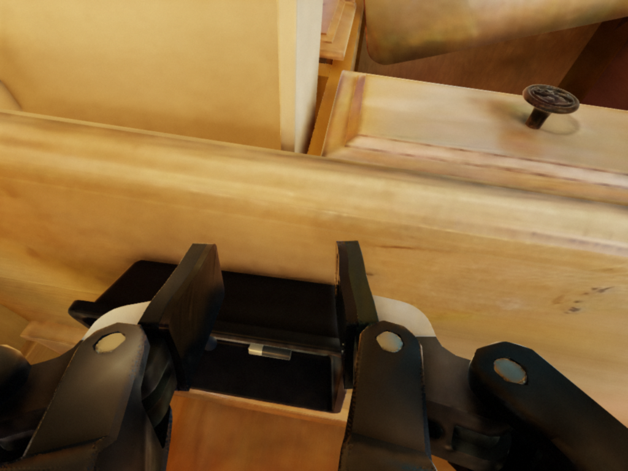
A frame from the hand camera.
Question: Gripper needs to go left or right to reach the small battery @ 271,351?
Answer: Left.

Question: how much further forward from the fingertips to the spot at 141,67
Answer: About 23.8 cm.

Question: Is the spot at 324,316 less than 3.9 cm from the gripper's fingertips?
Answer: No.

Question: What's the z-distance of the small battery @ 271,351 from the camera?
Answer: About 31.1 cm.

